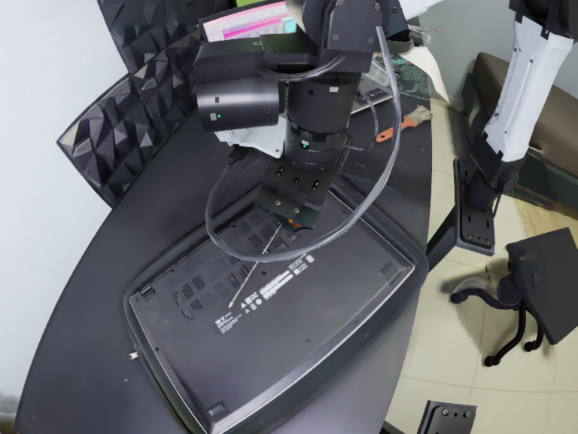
Operator: The spot at 53,378 from the pink handled paintbrush at 414,117, distance? Reply in plain English.
Robot: The vector from the spot at 53,378 to the pink handled paintbrush at 414,117 has a length of 37 inches.
Operator: Need depth of the spot at 298,423 from the camera. Reply in plain English.
Robot: The distance between the lens and the spot at 298,423 is 10 inches.
Operator: Would the spot at 241,1 be farther from the viewpoint than the white paper sheet at 422,54?
Robot: no
Operator: distance from the office chair at 532,271 to the spot at 301,297? Reply in plain English.
Robot: The direct distance between the office chair at 532,271 and the spot at 301,297 works out to 35 inches.
